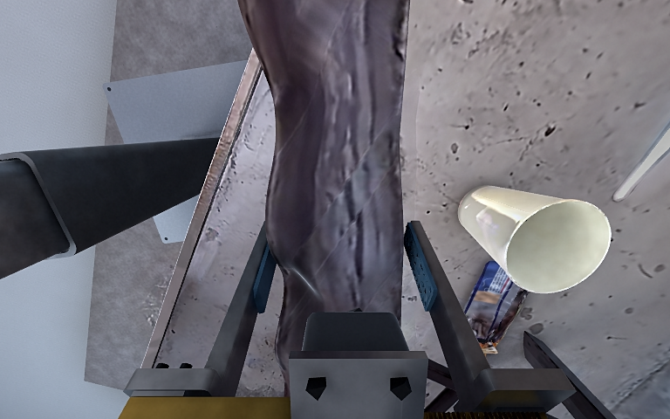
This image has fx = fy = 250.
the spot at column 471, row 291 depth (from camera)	34.6 cm.
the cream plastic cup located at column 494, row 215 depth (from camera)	23.2 cm.
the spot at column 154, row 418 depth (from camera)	7.3 cm.
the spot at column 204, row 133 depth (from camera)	84.9 cm.
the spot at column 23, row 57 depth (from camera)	103.1 cm.
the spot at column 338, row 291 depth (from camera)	13.8 cm.
